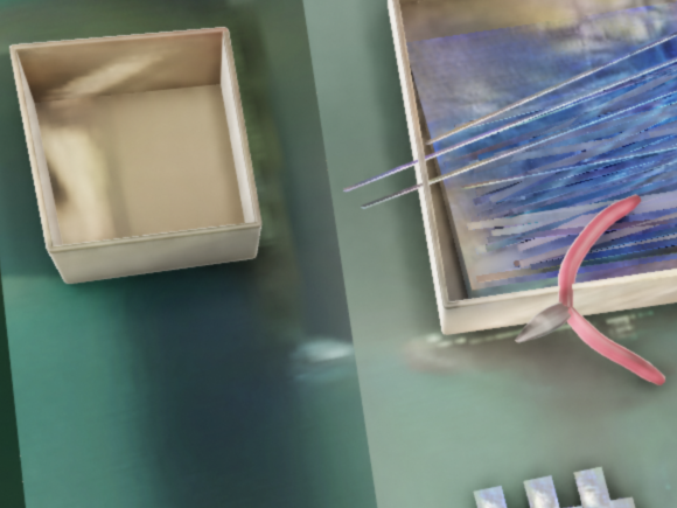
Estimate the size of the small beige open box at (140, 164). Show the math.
True span ≈ 13.3 cm
Opposite edges: (119, 36), (158, 272)
Span in pixels = sqrt((158 - 119)^2 + (272 - 36)^2) = 239 px
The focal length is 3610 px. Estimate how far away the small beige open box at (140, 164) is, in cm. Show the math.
Depth = focal length * true span / span in pixels = 3610 * 13.3 / 239 = 200.9 cm
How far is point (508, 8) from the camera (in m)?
2.06
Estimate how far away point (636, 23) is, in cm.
205.2
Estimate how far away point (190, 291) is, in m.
2.01
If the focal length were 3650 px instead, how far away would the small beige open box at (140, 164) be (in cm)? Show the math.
Depth = focal length * true span / span in pixels = 3650 * 13.3 / 239 = 203.1 cm
